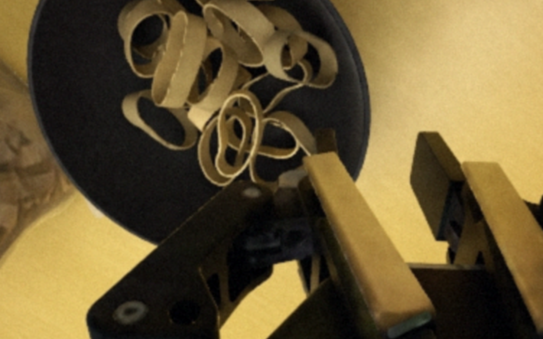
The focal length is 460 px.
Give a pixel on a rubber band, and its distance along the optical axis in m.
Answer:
[223,140], 0.262 m

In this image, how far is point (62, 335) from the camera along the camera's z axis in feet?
1.44

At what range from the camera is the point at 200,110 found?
266 mm

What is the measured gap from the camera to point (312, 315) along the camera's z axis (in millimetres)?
86

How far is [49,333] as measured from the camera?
44.3 centimetres

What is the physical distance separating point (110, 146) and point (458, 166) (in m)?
0.21

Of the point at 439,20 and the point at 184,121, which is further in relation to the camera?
the point at 184,121

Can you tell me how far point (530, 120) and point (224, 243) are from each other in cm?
22.7

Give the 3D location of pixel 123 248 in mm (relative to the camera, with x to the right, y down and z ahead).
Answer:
(-119, 64, 371)

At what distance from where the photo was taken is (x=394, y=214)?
0.31m

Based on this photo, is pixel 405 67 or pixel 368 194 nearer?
pixel 405 67

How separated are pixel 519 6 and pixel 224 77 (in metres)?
0.15

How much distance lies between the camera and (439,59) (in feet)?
0.84

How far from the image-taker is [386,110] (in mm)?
275

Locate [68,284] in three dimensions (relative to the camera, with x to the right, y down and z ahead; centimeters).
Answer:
(-17.8, 10.2, 40.4)

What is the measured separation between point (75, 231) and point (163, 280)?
314 millimetres

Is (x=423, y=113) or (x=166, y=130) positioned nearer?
(x=423, y=113)

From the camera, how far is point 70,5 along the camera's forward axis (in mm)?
230
